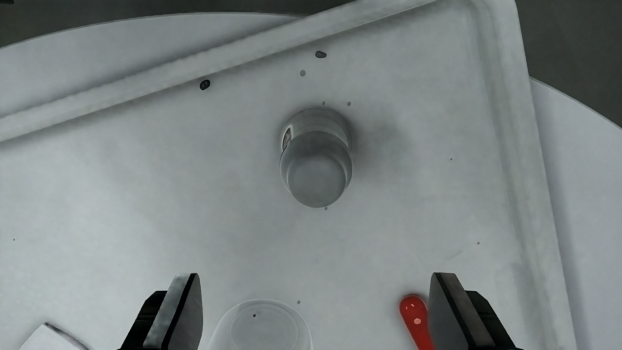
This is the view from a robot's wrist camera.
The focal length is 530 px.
From the camera, how far is the grey shaker seen at (303, 147)? Round it.
Around 10 in.
Can you measure the point at (171, 247) to the grey shaker seen at (303, 147)? Round it.
Straight line: 5 in.
Estimate depth: the point at (24, 183). Round it.
13 in or so.
Please compute the straight-line distance between the point at (24, 183) and the point at (359, 36). Round it.
Roughly 9 in in a straight line.
I'd like to know the distance between the point at (397, 249) and the point at (211, 335). Round it.
About 6 in.
